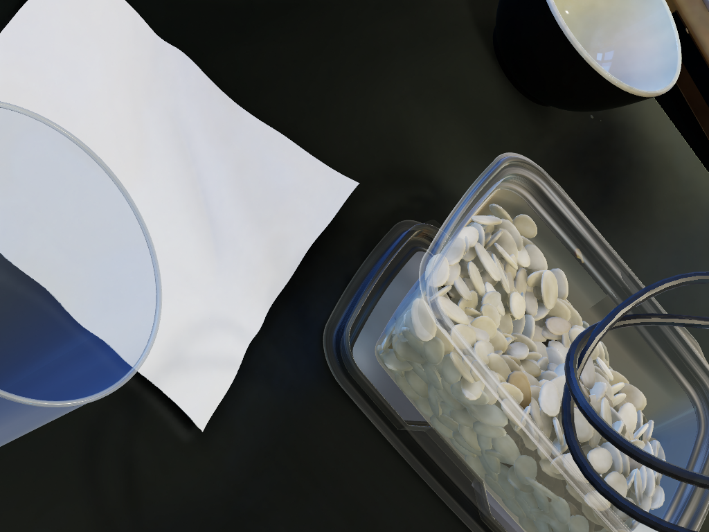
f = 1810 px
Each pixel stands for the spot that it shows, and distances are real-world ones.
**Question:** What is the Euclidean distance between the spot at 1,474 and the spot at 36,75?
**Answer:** approximately 0.186 meters

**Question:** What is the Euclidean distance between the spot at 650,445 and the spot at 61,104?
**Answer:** approximately 0.331 meters

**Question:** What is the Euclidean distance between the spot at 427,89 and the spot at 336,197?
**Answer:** approximately 0.140 meters

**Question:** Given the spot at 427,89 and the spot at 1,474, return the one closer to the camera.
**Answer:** the spot at 1,474

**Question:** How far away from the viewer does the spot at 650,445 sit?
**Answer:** approximately 0.887 meters

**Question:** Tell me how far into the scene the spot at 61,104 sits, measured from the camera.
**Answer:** approximately 0.778 meters

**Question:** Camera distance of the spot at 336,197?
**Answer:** approximately 0.854 meters

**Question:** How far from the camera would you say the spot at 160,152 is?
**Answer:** approximately 0.811 meters

